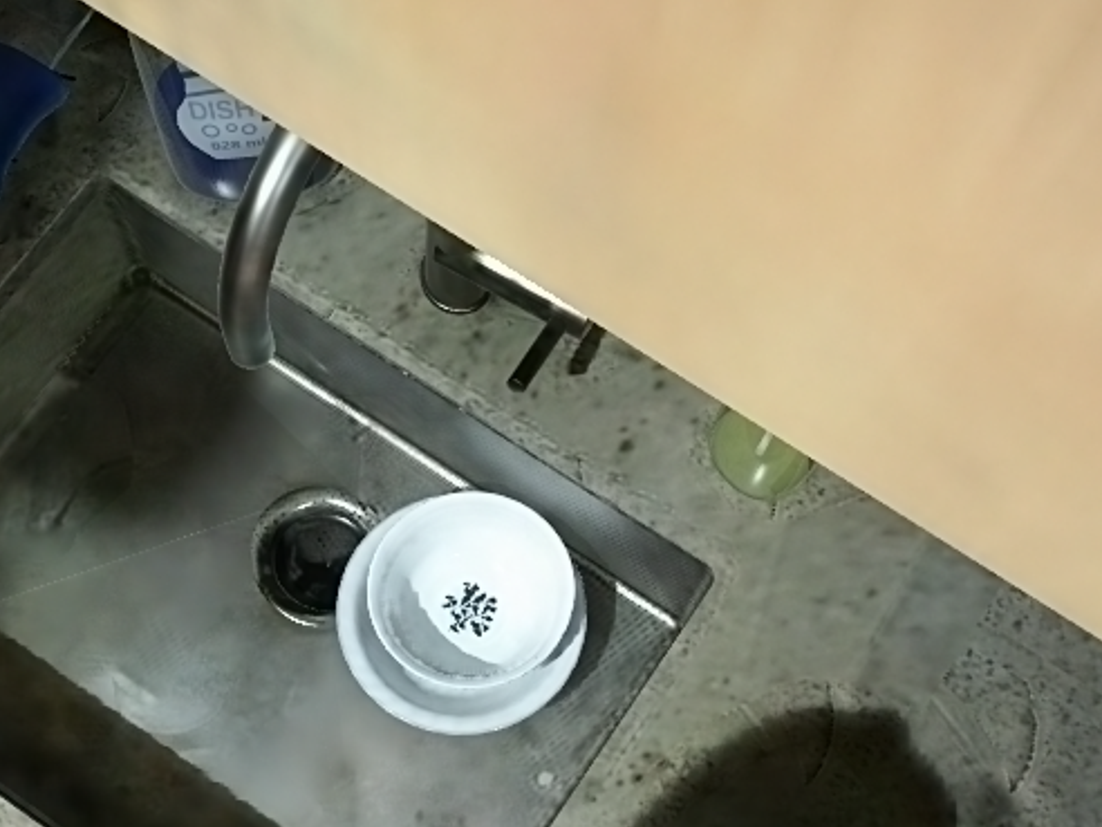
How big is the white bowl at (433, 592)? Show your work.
Physical size ≈ 14.9 cm
Edges: (399, 663), (543, 518)
Size in pixels = √((543 - 399)² + (663 - 518)²) = 204 px
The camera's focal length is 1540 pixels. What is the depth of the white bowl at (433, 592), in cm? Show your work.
Distance = focal length · physical size / size in pixels = 1540 · 14.9 / 204 = 112.5 cm
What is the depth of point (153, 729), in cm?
113.7
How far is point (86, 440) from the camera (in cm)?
119.3
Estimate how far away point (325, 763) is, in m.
1.133
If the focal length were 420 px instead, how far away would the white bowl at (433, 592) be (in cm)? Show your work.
Distance = focal length · physical size / size in pixels = 420 · 14.9 / 204 = 30.7 cm
